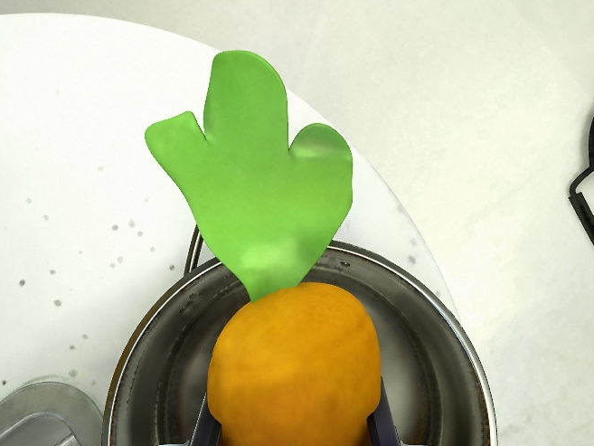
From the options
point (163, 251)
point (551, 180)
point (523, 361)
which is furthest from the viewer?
point (551, 180)

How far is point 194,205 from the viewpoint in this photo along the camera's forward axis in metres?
0.143

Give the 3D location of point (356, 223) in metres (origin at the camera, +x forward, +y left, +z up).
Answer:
(0.249, -0.028, 0.000)

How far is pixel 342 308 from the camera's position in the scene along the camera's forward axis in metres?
0.130

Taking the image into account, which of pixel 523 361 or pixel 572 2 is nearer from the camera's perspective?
pixel 523 361

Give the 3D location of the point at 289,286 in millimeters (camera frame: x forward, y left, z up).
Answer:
(139, 2, -17)

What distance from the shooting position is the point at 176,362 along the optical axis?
0.746ft

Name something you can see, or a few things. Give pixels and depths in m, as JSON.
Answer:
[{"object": "toy carrot", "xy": [306, 422], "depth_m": 0.119}]

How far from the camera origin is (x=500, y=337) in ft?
2.604

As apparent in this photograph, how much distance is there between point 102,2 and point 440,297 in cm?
88.6

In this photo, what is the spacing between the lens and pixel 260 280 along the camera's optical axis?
0.139m

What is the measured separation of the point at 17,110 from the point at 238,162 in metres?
0.180

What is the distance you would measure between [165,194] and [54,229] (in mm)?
54

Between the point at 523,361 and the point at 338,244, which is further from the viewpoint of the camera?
the point at 523,361

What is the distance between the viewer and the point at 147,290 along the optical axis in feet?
0.792

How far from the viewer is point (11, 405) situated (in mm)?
228

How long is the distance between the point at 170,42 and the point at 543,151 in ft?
2.477

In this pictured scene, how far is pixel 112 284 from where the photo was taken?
24.2 centimetres
